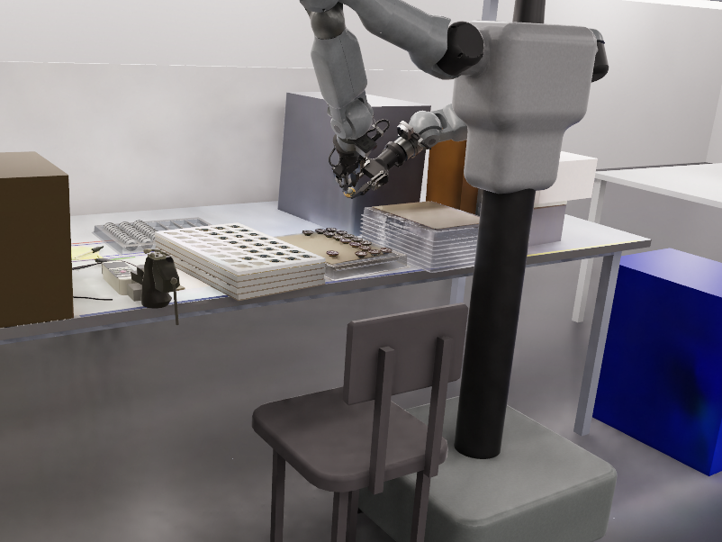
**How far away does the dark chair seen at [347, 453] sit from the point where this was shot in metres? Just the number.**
1.81

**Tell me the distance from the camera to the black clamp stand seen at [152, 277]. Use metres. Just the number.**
1.78

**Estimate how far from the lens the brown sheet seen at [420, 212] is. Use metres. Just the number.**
2.39

